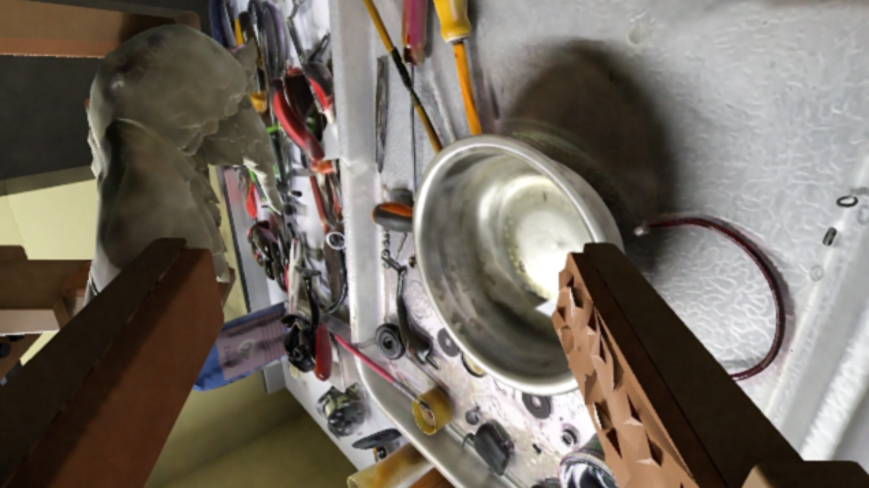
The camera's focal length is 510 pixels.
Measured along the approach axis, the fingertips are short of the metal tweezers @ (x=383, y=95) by 323 mm.
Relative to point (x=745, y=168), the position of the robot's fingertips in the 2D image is lower.
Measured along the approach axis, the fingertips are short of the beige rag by 34 mm.
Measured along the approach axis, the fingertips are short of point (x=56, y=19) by 41 mm.
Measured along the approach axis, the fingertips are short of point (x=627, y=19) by 186 mm.
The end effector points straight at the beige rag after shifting 35 mm to the left and 20 mm up.
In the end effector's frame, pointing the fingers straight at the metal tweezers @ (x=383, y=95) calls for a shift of 14 mm to the left and 53 mm down.
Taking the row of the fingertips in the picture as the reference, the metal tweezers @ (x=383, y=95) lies above it.
